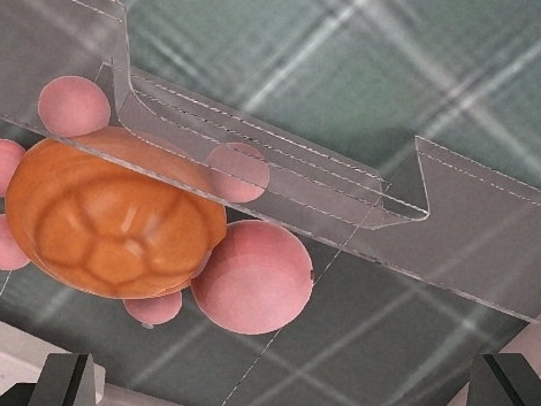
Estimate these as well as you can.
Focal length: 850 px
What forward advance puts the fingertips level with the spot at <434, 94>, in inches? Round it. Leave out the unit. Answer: 3
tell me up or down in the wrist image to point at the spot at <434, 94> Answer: up
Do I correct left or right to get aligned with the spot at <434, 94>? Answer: right
